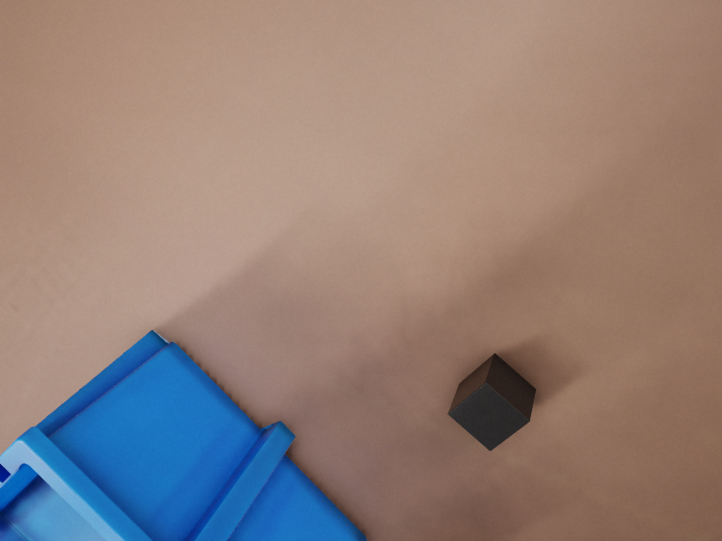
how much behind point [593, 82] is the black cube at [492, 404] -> 56 mm
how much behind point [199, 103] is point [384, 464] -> 70 mm
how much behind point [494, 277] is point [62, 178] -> 76 mm
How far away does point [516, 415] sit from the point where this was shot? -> 422 mm
